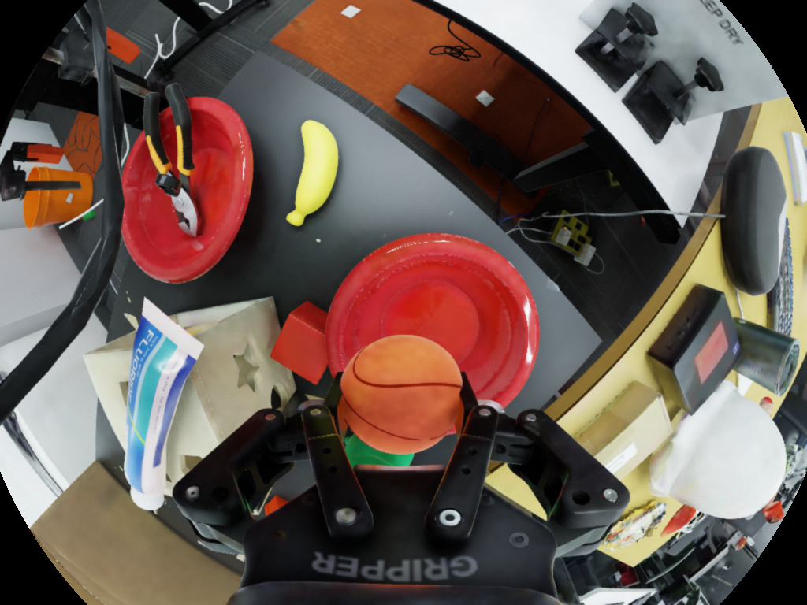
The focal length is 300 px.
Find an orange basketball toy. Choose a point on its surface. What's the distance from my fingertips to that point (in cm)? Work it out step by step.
Where the fingertips would meet: at (401, 384), depth ≈ 16.3 cm
Orange basketball toy: at (405, 382), depth ≈ 12.0 cm
Forward = object depth - fingertip depth = 12.0 - 16.3 = -4.3 cm
Right of the fingertips ≈ 0.2 cm
Down from the fingertips ≈ -1.2 cm
Distance = √(forward² + right² + down²) = √((-4.3)² + 0.2² + (-1.2)²) = 4.5 cm
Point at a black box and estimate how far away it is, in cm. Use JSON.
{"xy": [696, 332], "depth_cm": 21.0}
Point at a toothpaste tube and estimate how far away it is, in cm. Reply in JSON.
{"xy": [150, 387], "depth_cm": 12.2}
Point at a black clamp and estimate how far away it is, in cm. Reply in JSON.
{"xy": [665, 96], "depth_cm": 22.9}
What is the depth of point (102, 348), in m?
0.163
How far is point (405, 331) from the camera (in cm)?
28.1
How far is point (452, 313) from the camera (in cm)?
27.7
